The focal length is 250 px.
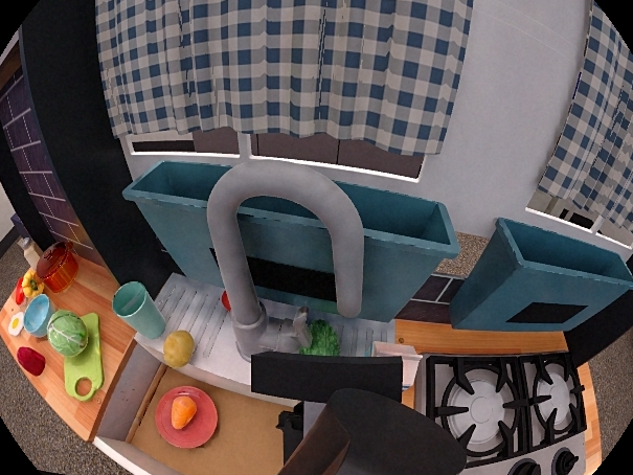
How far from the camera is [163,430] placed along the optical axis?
0.222 metres

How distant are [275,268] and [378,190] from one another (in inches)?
3.93

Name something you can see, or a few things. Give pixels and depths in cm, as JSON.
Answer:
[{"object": "yellow potato", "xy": [179, 346], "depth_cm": 22.2}, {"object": "reddish-brown pot", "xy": [67, 269], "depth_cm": 26.9}, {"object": "red plate", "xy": [163, 415], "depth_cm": 24.0}, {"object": "green cutting board", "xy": [85, 368], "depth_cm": 19.0}, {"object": "tap spout", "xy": [346, 223], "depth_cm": 11.6}, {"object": "green cabbage", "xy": [69, 338], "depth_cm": 17.6}]

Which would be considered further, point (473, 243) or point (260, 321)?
point (473, 243)

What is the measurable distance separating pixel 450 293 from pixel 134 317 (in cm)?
34.2

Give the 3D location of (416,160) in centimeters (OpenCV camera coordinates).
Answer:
(50.9, -38.9, 116.2)

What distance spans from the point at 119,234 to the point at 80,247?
215 mm

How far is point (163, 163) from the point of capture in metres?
0.195

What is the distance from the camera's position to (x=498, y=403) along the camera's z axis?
0.617 ft

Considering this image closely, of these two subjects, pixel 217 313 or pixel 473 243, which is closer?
pixel 217 313

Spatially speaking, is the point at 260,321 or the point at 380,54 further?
the point at 260,321

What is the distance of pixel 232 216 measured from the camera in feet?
0.434

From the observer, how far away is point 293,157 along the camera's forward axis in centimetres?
128.6

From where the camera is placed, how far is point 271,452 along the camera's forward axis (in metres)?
0.231

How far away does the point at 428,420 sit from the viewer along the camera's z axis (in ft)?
0.263

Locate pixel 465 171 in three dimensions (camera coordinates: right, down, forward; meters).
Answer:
(0.108, -0.048, 0.156)

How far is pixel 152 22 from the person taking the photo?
10.4 cm

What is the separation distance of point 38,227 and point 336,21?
593 millimetres
